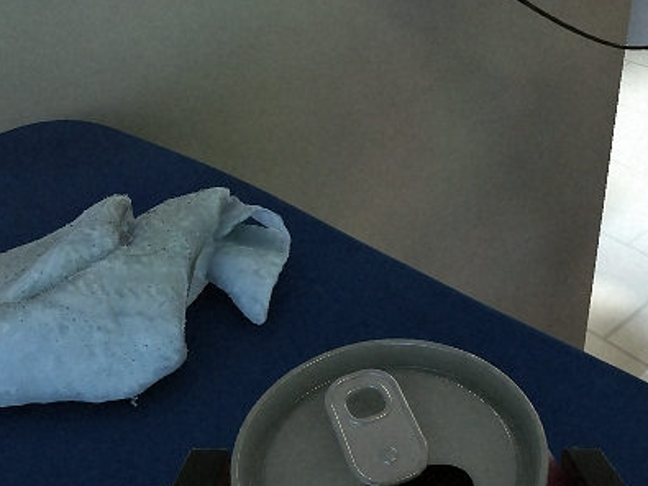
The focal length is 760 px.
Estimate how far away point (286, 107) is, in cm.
65.5
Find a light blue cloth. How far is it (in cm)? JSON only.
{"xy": [117, 299], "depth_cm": 28.7}
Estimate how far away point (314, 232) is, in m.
0.407
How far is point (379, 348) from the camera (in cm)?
14.7
